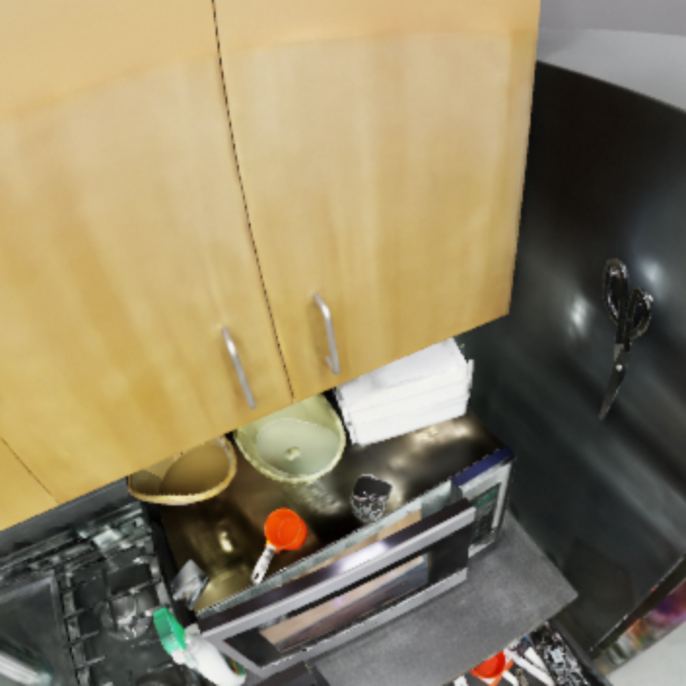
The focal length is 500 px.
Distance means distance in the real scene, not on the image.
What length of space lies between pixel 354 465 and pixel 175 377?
1.177 ft

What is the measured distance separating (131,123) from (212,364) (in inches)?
10.81

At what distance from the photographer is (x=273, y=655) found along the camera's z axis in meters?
0.74

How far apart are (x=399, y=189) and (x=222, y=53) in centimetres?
23.9

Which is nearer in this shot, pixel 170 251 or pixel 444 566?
pixel 170 251

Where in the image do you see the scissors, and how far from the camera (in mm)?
[636,333], 470 mm

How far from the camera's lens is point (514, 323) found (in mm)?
750

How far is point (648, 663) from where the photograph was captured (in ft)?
4.20

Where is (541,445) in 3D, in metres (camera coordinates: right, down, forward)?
(0.335, 0.177, 0.798)

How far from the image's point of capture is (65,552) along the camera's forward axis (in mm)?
937

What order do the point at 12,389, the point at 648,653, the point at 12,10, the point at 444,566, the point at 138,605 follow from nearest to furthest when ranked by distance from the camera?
the point at 12,10 < the point at 12,389 < the point at 444,566 < the point at 138,605 < the point at 648,653

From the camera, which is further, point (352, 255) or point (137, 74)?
point (352, 255)

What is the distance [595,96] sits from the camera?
16.91 inches

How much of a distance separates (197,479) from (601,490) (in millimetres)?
649

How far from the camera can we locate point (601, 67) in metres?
0.47

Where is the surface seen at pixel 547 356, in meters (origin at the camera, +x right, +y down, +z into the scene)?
(0.297, 0.019, 0.693)

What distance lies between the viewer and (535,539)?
948 millimetres

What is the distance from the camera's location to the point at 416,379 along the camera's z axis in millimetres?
734
